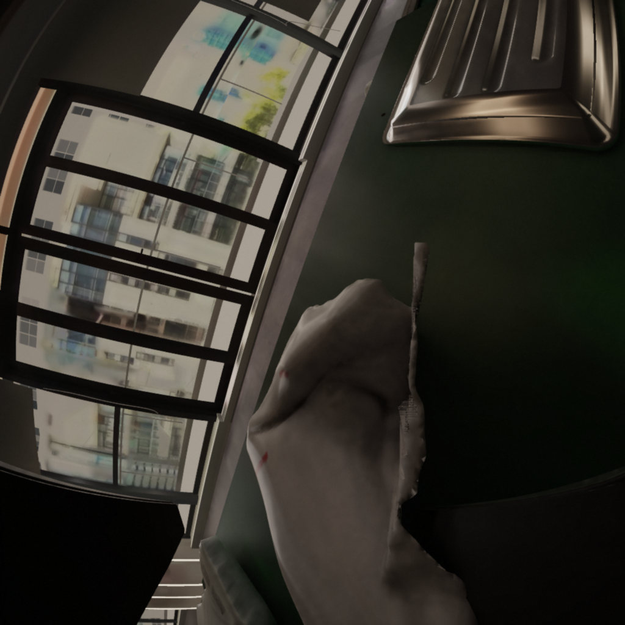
how to center the jaws on the surface at column 414, row 138? left or right, up or down, how much
Measure in centimeters. Use a full sentence. Answer: Along its own axes, the gripper should go toward the surface at column 414, row 138 by 9.9 cm right and 19.5 cm up.
To point my fingers straight at the surface at column 589, row 219, up or down in my image? Use a full sentence. Answer: To be aimed dead at the surface at column 589, row 219, I should move in my camera view up.
If the gripper moves 8 cm in the direction it points, is it still short of the small white package at column 350, row 471, or not? Answer: no
does the surface at column 340, row 414 fall within 20 cm of gripper tips Answer: yes
Is the small white package at column 350, row 471 left or right of the gripper, and by how much in centimeters? Use a full sentence. Answer: The off-center distance of the small white package at column 350, row 471 from the gripper centerline is 2.1 cm right.
how far left or right do the fingers have to go to be in line with the surface at column 589, row 219
Measure in centimeters. Use a full sentence. Answer: To be in line with the surface at column 589, row 219, the fingertips should slide 15.3 cm right.
